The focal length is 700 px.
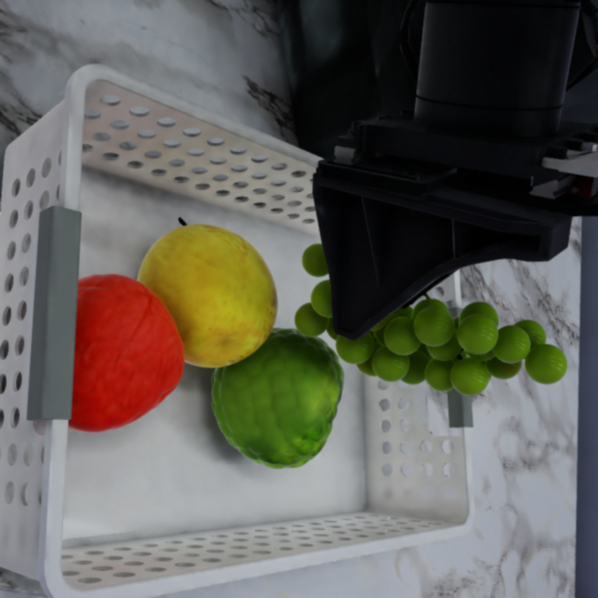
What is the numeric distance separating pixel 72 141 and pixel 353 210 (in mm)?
117

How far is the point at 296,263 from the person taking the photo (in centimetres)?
47.6

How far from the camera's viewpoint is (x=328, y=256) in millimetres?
307

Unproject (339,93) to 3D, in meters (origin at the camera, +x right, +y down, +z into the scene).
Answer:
(0.027, -0.138, 0.469)

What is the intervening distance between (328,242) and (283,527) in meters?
0.189

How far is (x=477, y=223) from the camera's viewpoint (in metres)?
0.248

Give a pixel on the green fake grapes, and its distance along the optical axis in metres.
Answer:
[423, 336], 0.317 metres

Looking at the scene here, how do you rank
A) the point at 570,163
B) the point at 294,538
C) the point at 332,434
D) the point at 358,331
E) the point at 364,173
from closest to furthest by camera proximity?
the point at 570,163 < the point at 364,173 < the point at 358,331 < the point at 294,538 < the point at 332,434

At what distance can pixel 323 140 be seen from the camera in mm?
483

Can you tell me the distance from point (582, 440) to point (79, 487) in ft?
2.230

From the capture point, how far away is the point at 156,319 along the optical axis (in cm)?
29.7

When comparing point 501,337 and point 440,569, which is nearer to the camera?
point 501,337

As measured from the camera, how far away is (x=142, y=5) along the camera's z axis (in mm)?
417

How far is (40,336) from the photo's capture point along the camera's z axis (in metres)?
0.253

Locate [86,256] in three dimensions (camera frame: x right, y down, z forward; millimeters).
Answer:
(-109, -22, 359)

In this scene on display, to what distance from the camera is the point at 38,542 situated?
25.4 cm

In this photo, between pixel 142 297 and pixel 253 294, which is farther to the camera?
pixel 253 294

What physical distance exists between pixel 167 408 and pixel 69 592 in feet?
0.475

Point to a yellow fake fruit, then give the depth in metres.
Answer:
(238, 302), 0.332 metres
